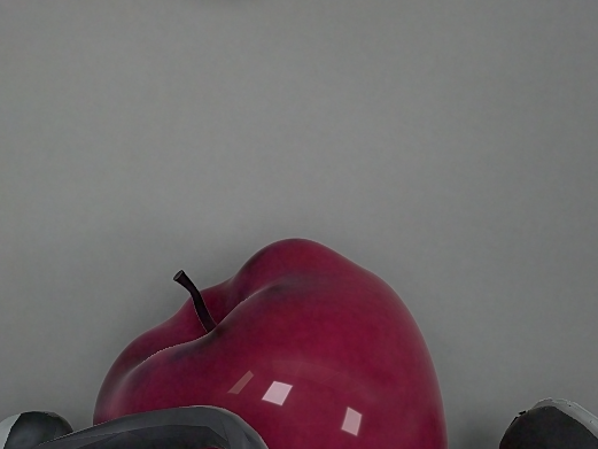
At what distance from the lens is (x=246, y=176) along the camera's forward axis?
0.164 meters

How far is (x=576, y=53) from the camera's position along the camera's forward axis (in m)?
0.187

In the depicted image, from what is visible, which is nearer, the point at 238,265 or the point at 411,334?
the point at 411,334

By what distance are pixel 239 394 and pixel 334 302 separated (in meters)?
0.024

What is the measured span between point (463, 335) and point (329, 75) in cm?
9.5

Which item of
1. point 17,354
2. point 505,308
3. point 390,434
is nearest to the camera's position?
point 390,434

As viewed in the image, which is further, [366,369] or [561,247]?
[561,247]

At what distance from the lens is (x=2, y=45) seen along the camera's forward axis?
0.160 m

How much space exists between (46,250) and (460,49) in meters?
0.152

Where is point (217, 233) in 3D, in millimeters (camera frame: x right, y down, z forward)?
(-26, 3, 160)

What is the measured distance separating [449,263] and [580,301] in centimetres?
4.5

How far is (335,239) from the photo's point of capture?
0.165 metres

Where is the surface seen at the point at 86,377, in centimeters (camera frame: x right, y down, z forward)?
(-6.2, 4.4, 14.9)

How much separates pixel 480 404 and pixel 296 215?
8.1 cm

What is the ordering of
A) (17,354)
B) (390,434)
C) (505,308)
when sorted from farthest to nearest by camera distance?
(505,308)
(17,354)
(390,434)

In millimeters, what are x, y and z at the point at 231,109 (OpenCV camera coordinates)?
(-22, -38, 167)

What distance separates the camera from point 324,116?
0.171 m

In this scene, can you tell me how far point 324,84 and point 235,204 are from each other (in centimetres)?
5.1

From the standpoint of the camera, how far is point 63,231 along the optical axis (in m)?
0.154

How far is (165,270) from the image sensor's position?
0.156 meters

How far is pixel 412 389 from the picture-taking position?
0.093 m

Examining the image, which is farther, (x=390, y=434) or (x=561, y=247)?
(x=561, y=247)

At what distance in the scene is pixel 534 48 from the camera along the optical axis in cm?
18.5
